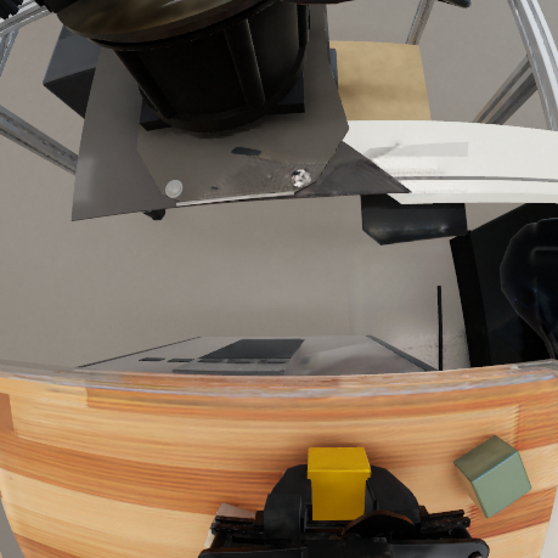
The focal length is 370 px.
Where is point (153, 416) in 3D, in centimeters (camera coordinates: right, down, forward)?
(-7.1, 7.5, 18.8)

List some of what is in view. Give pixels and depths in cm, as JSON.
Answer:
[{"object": "green block", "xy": [482, 469], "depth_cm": 14.4}]

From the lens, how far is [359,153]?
172 mm

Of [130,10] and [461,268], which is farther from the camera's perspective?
[461,268]

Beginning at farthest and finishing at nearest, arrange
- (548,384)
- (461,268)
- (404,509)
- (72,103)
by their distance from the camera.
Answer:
(461,268), (72,103), (548,384), (404,509)

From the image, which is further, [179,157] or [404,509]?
[179,157]

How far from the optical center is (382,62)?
1.860ft

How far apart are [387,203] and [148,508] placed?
9.28 inches

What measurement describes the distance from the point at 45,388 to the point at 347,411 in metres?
0.186

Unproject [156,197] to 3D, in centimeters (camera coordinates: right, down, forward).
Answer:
(-6.4, -4.2, 18.3)

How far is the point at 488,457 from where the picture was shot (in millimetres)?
150

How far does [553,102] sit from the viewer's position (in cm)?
19.6

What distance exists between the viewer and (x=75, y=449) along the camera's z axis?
0.630 feet

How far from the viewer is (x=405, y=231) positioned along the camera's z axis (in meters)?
0.208

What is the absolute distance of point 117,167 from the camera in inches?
7.37

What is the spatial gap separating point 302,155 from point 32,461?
10.31 inches

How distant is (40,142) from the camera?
0.359m

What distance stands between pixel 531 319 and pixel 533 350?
0.250ft
